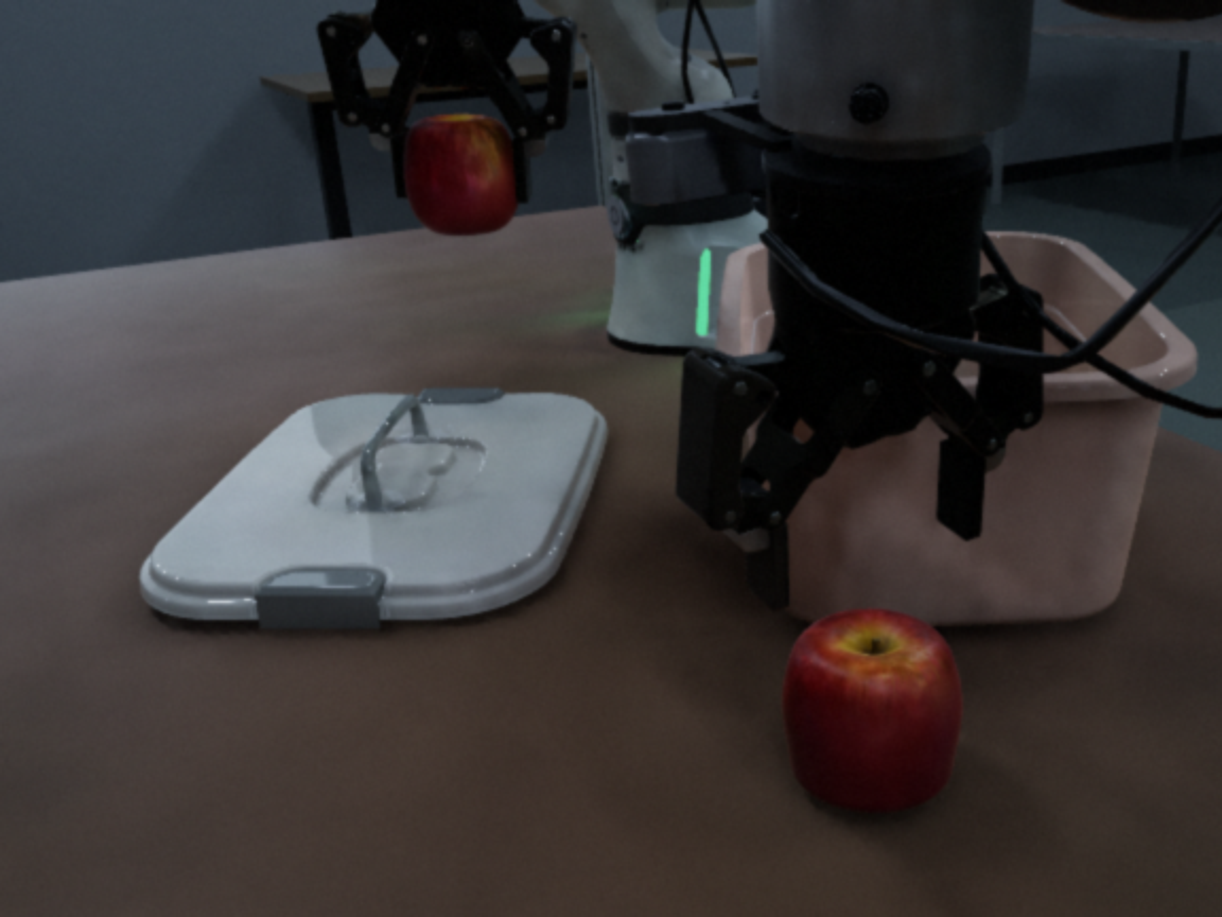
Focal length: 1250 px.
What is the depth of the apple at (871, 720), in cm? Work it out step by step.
Real size ≈ 8.3 cm
Edge pixels: (871, 609), (871, 812)
Size in the image = 812 − 609 = 203 px
Distance from the camera = focal length × real size / size in the image = 1250 × 8.3 / 203 = 51.1 cm
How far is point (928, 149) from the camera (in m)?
0.39
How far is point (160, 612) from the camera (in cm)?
69.7
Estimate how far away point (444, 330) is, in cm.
121.6
